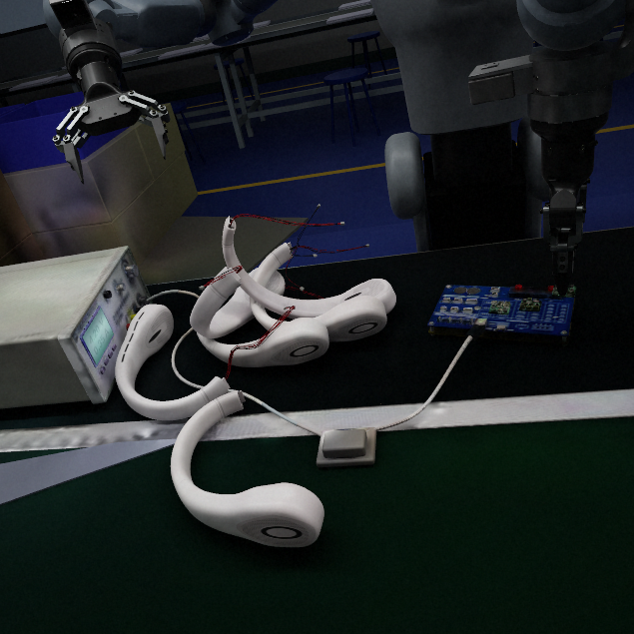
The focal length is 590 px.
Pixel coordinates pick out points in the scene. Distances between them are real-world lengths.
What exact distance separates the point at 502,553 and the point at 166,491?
340 millimetres

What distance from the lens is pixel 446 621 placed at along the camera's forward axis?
447 mm

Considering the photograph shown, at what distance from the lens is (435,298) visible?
834mm

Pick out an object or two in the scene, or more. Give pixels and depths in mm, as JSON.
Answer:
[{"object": "white curved casing", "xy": [138, 343], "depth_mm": 816}, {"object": "blue test circuit board", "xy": [517, 325], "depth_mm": 710}, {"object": "white cable", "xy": [475, 333], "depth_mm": 699}, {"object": "small stacked box", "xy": [354, 446], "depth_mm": 590}, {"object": "white neckband", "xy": [345, 323], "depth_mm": 745}]

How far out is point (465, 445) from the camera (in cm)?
59.1

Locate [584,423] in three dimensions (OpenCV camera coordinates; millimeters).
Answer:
(264, 105, 584)

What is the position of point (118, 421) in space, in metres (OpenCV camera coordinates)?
(-0.249, 0.131, 0.740)

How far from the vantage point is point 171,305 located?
982 mm

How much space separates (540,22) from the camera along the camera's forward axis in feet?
1.65

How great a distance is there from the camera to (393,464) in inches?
23.19

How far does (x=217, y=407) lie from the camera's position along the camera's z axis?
2.256 ft

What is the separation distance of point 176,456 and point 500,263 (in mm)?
544

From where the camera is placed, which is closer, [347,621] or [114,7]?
[347,621]

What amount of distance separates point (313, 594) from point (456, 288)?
46.3 cm

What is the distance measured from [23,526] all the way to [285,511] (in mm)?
315

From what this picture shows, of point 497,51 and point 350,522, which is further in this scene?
point 497,51

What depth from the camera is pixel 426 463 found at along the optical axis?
0.58 metres

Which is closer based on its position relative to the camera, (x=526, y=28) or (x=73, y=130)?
(x=526, y=28)
